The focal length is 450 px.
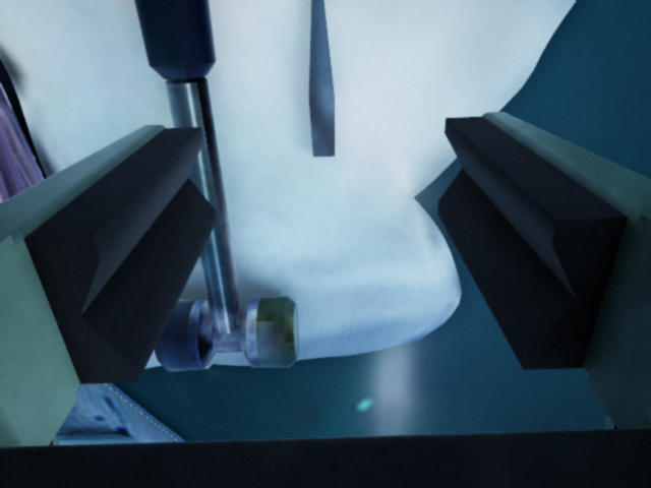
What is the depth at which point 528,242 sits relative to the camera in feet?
0.213

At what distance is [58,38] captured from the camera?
152 millimetres

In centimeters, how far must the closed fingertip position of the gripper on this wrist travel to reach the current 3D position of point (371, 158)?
7.4

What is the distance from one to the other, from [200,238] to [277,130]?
8.7 cm

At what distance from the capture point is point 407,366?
0.738 ft

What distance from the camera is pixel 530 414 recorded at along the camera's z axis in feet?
0.790

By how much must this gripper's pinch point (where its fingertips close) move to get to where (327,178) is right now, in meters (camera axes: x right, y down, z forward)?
(0.001, -0.008, 0.075)

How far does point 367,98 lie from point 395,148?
2.1cm

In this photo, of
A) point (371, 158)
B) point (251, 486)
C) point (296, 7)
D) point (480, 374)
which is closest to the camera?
point (251, 486)

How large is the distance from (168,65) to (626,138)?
0.166 m

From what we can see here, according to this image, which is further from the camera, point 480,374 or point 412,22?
point 480,374

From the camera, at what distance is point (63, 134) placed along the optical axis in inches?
6.55

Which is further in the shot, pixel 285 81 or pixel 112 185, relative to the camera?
pixel 285 81

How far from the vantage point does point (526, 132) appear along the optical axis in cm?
7.6

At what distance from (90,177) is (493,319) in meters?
0.191

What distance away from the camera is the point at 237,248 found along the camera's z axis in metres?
0.188

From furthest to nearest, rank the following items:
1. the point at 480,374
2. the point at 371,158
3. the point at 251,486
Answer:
the point at 480,374, the point at 371,158, the point at 251,486

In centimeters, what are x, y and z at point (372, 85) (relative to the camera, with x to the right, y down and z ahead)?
(1.7, -5.6, 15.9)

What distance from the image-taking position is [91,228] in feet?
0.165

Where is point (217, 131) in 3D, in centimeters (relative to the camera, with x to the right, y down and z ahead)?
(-4.0, -4.1, 16.6)

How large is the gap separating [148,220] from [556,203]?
57 mm

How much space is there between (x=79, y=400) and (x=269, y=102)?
182 millimetres

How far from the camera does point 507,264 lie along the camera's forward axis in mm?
68

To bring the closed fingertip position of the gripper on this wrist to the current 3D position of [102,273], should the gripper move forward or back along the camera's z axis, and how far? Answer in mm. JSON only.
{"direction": "back", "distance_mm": 45}

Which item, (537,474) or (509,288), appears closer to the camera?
(537,474)

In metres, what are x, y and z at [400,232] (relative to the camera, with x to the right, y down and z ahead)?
(0.031, -0.005, 0.185)

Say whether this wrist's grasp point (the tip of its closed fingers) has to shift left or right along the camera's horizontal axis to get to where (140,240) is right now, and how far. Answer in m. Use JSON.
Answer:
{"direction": "left", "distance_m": 0.029}
